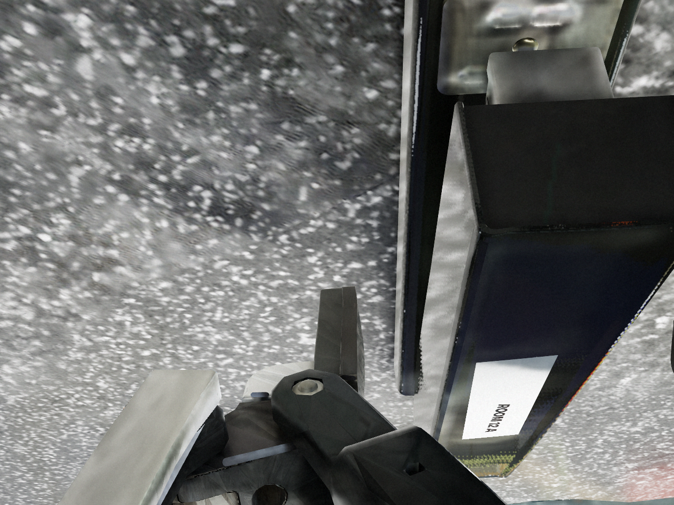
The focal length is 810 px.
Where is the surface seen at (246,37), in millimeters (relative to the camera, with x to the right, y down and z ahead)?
(-16, -38, 141)

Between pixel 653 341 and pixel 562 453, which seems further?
pixel 562 453

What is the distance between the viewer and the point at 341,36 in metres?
0.142

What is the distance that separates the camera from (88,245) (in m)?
0.197

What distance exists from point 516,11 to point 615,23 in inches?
0.63

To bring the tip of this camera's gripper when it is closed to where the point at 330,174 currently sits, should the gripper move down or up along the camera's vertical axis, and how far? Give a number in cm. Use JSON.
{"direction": "up", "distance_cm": 2.9}

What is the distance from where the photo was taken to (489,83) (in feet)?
0.375

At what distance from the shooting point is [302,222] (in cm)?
19.1

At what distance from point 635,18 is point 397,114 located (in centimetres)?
4.9

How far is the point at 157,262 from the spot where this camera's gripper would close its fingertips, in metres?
0.090

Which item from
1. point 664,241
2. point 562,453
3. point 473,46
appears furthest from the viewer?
point 562,453

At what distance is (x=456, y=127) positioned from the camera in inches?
4.03

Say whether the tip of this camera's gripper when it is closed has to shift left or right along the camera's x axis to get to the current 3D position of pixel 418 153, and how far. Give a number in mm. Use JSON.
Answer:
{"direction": "left", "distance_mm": 21}

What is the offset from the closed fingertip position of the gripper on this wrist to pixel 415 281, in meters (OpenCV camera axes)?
(-0.018, -0.005, 0.021)

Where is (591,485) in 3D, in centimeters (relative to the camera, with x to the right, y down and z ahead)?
(12.1, 11.1, 38.6)

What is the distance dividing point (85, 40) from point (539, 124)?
83mm

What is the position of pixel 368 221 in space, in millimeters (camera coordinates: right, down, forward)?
(7, -7, 191)

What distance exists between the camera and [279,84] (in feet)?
0.497

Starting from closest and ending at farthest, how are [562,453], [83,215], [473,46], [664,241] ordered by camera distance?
[664,241] < [473,46] < [83,215] < [562,453]

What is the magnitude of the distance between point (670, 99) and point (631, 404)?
8.61 inches

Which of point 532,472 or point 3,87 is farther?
point 532,472

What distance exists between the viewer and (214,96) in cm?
15.4

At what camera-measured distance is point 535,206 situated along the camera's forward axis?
96 millimetres

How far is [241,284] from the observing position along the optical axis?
0.215 meters

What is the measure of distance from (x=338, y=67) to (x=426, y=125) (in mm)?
20

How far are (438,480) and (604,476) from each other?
1.027 feet
